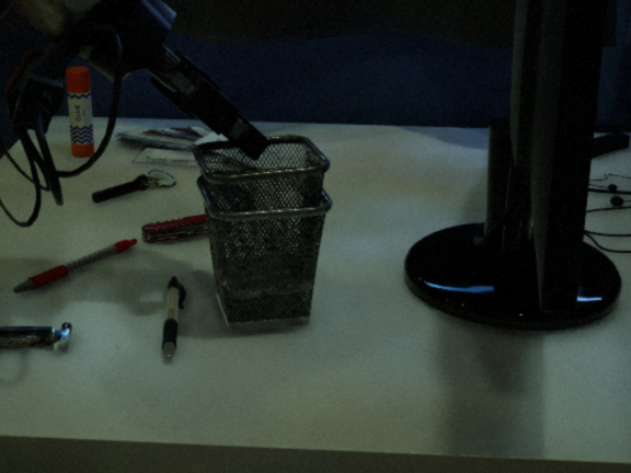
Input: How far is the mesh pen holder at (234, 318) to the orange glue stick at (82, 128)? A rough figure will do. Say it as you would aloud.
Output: Forty-six centimetres
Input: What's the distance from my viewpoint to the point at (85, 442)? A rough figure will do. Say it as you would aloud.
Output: Seventy-four centimetres
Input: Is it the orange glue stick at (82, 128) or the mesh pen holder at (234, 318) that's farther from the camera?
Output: The orange glue stick
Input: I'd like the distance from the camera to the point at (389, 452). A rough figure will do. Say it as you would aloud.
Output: Seventy-three centimetres
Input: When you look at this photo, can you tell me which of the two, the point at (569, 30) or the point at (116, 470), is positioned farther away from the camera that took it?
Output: The point at (116, 470)
